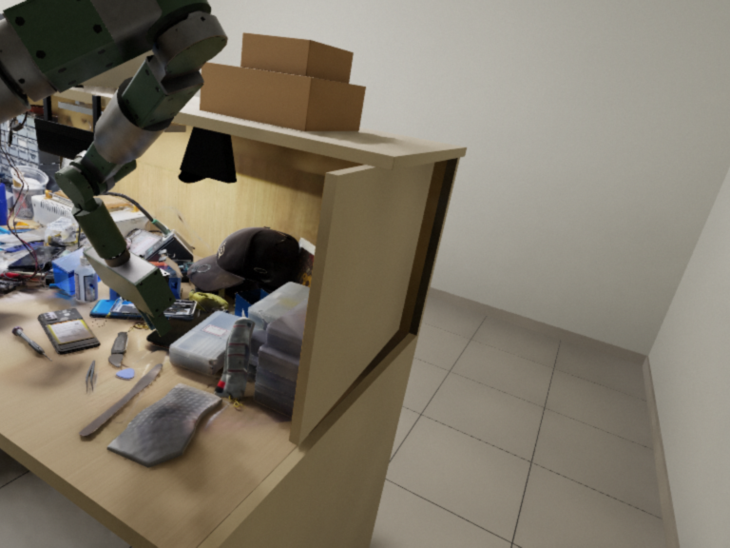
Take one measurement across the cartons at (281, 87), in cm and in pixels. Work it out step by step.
True size ≈ 15.2 cm
Edges: (276, 125), (290, 38)
Apparent size = √((290 - 276)² + (125 - 38)²) = 88 px
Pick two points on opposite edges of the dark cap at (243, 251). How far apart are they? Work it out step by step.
True size ≈ 14.4 cm
Edges: (243, 228), (243, 286)
Apparent size = 286 - 228 = 58 px
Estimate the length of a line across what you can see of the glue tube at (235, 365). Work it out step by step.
True size ≈ 14.3 cm
Edges: (227, 397), (248, 318)
Apparent size = √((248 - 227)² + (397 - 318)²) = 82 px
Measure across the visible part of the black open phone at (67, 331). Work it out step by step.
True size ≈ 8.1 cm
Edges: (50, 341), (85, 321)
Apparent size = √((85 - 50)² + (341 - 321)²) = 40 px
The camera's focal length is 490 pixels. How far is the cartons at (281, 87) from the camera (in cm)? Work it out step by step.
Distance = focal length × true size / apparent size = 490 × 15.2 / 88 = 84.6 cm
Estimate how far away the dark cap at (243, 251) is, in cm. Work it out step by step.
Distance = focal length × true size / apparent size = 490 × 14.4 / 58 = 121.7 cm
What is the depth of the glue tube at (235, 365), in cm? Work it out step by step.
Distance = focal length × true size / apparent size = 490 × 14.3 / 82 = 85.5 cm
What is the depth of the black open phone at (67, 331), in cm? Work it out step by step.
Distance = focal length × true size / apparent size = 490 × 8.1 / 40 = 99.2 cm
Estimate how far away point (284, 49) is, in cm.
87.5
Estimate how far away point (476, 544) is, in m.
1.566
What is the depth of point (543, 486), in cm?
185.5
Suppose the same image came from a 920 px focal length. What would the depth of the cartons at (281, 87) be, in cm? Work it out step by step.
Distance = focal length × true size / apparent size = 920 × 15.2 / 88 = 158.9 cm
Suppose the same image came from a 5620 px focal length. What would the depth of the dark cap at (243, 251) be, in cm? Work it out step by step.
Distance = focal length × true size / apparent size = 5620 × 14.4 / 58 = 1395.3 cm
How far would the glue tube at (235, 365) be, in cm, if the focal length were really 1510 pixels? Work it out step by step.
Distance = focal length × true size / apparent size = 1510 × 14.3 / 82 = 263.3 cm
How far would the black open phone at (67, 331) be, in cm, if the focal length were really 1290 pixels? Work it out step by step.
Distance = focal length × true size / apparent size = 1290 × 8.1 / 40 = 261.2 cm
